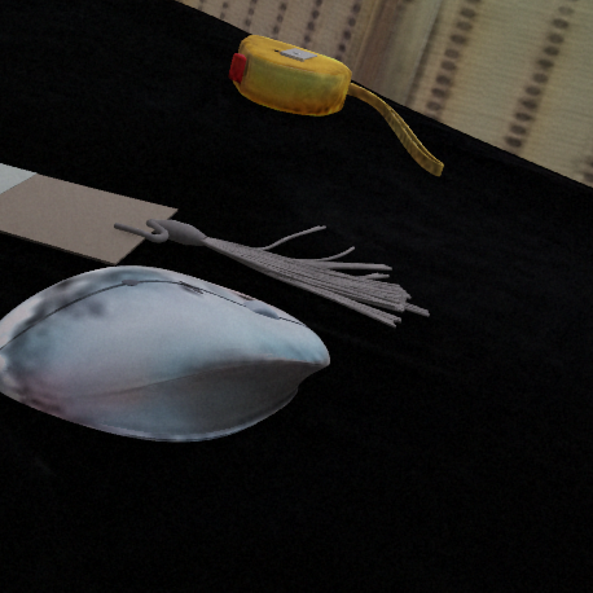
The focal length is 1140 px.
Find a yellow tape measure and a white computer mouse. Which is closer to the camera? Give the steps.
Yellow tape measure: pixel (307, 89), depth ≈ 68.5 cm
White computer mouse: pixel (215, 346), depth ≈ 31.3 cm
Depths: 31.3 < 68.5
Answer: white computer mouse
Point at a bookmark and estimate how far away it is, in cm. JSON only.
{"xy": [33, 196], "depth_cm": 45.2}
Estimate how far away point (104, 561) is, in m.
0.254
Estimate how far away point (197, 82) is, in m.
0.732
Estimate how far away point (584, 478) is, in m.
0.342
